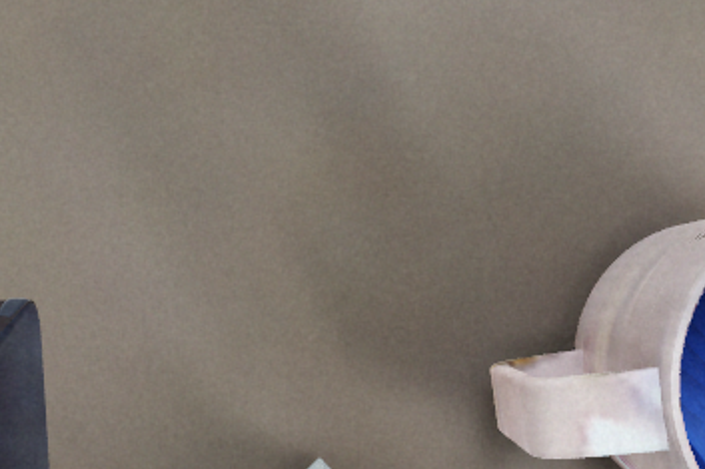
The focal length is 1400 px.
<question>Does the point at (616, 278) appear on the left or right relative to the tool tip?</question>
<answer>right</answer>
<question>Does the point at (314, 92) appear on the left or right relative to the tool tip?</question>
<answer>left</answer>
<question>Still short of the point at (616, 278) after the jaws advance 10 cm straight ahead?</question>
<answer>Yes.</answer>
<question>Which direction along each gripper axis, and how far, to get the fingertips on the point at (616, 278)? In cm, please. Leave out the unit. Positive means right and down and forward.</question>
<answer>5.4, 5.2, 23.2</answer>
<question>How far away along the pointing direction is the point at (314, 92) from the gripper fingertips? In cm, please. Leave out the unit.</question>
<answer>26.1</answer>
